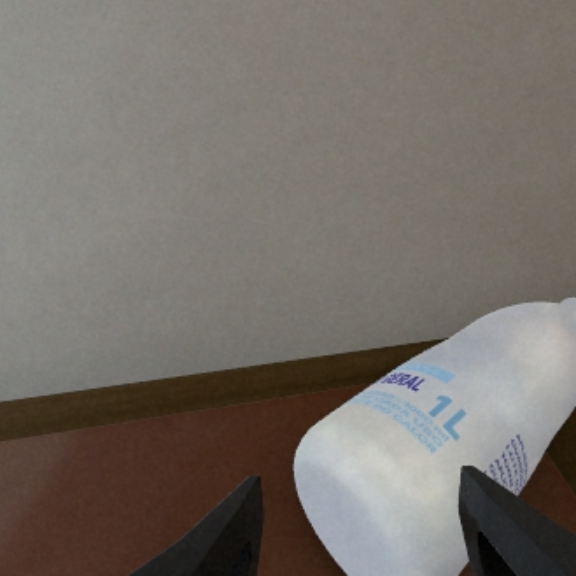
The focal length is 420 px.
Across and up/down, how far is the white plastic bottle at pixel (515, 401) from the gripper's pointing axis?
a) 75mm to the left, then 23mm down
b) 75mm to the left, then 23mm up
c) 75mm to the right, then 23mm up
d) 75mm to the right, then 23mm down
d)
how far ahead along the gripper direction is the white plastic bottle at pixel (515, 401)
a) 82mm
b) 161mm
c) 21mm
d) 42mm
a)
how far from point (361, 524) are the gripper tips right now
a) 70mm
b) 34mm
a)
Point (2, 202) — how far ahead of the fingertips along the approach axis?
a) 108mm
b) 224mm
b)
